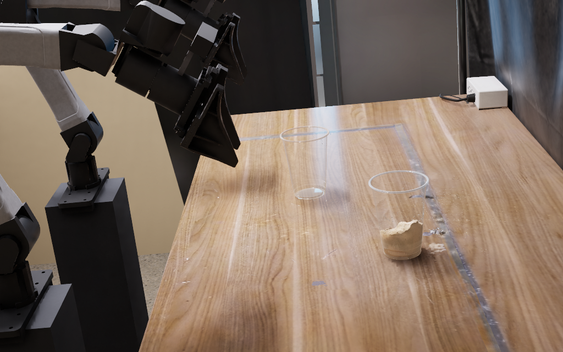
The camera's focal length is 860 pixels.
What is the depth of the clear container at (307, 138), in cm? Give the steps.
Real span ≈ 14.4 cm
Edge pixels: (301, 199), (305, 125)
Span in the image = √((305 - 301)² + (199 - 125)²) = 74 px
Depth = focal length × real span / span in the image = 860 × 14.4 / 74 = 167.4 cm
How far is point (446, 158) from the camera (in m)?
1.781
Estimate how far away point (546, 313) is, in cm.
117.3
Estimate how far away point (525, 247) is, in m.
1.364
